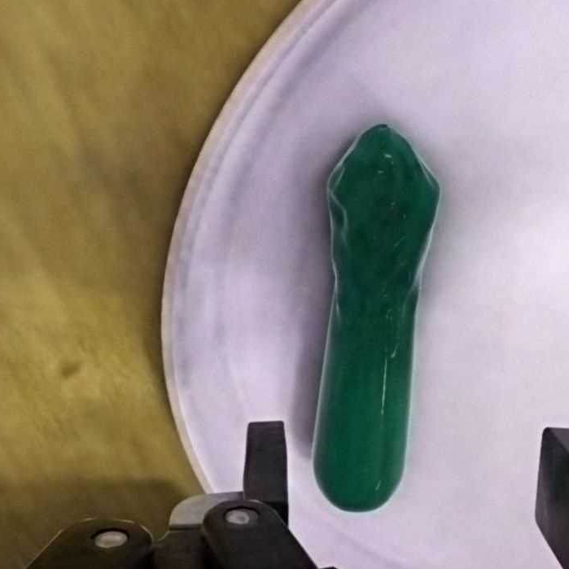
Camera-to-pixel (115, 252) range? 21.3 centimeters
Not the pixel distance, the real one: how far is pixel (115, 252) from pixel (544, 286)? 11.3 centimeters
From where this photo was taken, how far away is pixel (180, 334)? 19.8 centimeters
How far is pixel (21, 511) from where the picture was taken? 25.8 centimeters
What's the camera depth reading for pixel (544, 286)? 21.4 centimeters
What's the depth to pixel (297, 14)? 16.0 centimeters
